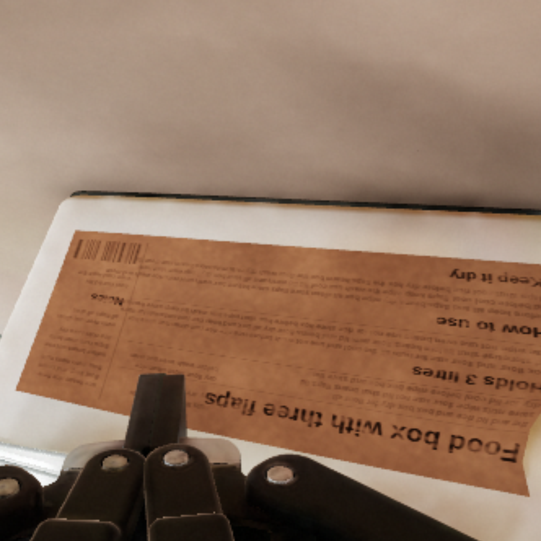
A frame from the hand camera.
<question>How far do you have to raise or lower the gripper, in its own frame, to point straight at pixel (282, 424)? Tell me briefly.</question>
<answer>Move the gripper 1.6 cm down.</answer>
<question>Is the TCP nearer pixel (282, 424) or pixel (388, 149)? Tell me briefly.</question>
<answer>That's pixel (282, 424).</answer>
